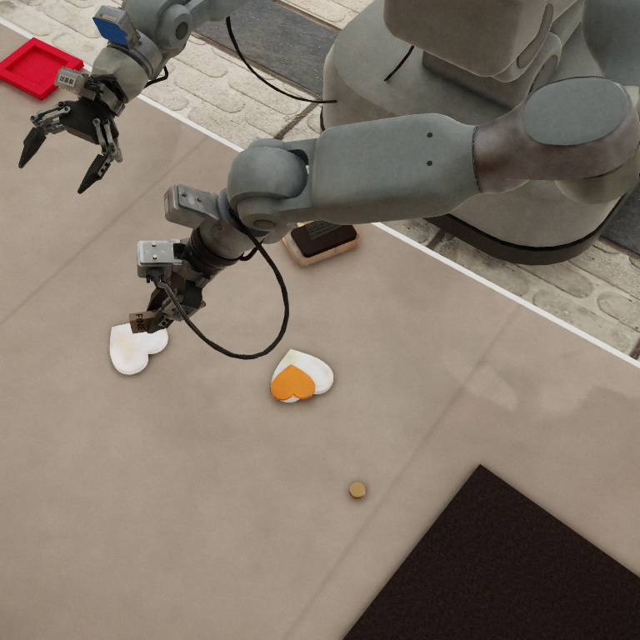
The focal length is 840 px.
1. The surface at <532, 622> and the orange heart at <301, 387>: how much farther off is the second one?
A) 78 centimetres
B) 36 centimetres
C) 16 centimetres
C)
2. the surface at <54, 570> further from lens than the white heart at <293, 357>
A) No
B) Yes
A)
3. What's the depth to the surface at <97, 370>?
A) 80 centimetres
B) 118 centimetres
B)
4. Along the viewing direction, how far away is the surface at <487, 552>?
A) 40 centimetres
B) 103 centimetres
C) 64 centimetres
B)
